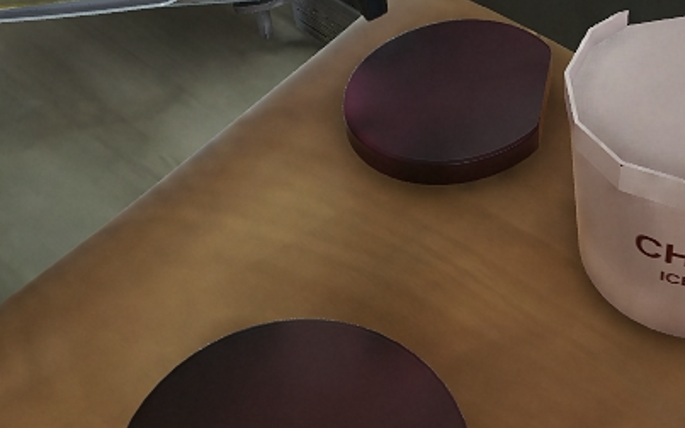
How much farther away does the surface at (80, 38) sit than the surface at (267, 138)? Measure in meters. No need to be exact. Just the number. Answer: 1.1
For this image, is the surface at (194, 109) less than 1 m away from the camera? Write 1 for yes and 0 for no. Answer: 0
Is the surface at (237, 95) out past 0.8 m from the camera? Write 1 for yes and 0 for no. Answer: 1
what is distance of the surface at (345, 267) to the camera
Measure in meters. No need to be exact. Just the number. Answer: 0.5
